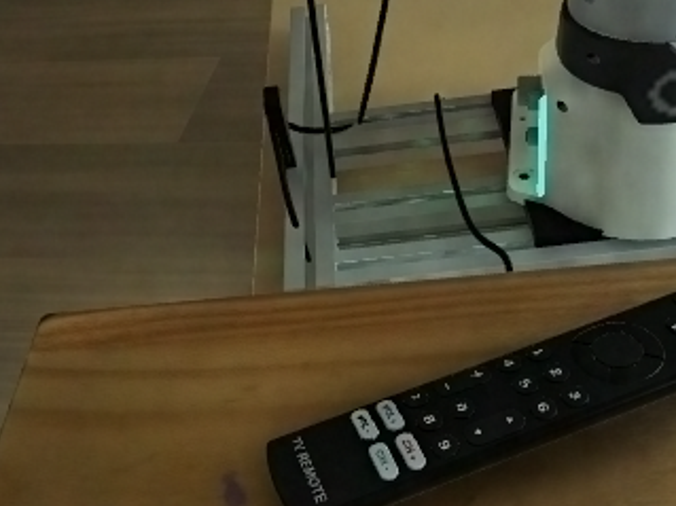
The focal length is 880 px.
### Which of pixel 562,346 and pixel 507,34 is at the greater distance from the camera?
pixel 507,34

### Is it the case that pixel 488,301 is closer to the camera than the black remote control at 371,462?
No.

### Need depth of pixel 164,485 from the camera. (in inches)
11.2

### distance from camera to pixel 660,142 in inches?
22.3

### Is pixel 503,166 nearer to the camera than pixel 41,403, or the other way round?
pixel 41,403

### Work out how far pixel 562,346 is from the black remote control at 371,462. (in inches)
3.1

